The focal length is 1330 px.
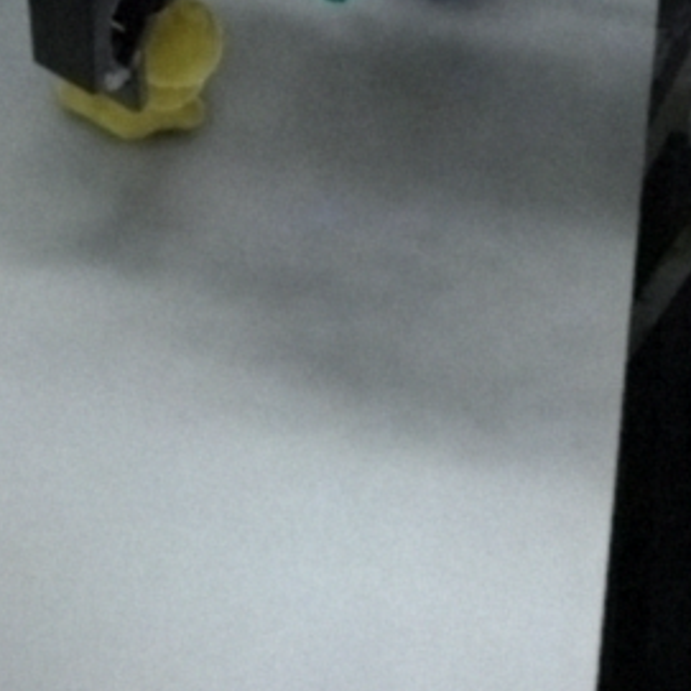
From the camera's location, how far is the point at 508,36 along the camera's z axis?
2.120ft

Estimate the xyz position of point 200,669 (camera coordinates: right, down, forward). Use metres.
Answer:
(-0.054, 0.122, 0.515)

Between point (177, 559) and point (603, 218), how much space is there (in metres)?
0.246

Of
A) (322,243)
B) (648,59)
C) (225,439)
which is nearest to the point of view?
(225,439)

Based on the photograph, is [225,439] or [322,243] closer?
[225,439]

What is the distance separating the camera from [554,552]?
0.544 m

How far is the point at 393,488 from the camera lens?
0.549m

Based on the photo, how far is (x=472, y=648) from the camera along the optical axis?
52.5 cm

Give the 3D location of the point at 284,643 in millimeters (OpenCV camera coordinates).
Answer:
(-23, 114, 521)

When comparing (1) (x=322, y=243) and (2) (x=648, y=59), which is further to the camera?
(2) (x=648, y=59)

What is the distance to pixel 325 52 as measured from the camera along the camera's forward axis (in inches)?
24.90

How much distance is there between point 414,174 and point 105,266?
5.69 inches

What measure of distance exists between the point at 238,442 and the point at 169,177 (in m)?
0.129

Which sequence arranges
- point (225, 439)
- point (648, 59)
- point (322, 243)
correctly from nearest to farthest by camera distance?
1. point (225, 439)
2. point (322, 243)
3. point (648, 59)

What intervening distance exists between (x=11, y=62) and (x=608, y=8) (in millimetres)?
292

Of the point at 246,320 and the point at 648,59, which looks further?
the point at 648,59

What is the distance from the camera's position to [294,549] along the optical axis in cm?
53.6

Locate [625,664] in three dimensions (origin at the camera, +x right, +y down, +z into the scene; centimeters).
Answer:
(20.7, 23.5, 98.1)

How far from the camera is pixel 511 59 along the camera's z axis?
64.1 cm

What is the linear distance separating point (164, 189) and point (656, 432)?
541 mm

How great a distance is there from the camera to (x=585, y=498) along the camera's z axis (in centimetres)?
55.4

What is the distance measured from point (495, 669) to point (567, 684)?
0.029 meters

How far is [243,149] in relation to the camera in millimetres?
607
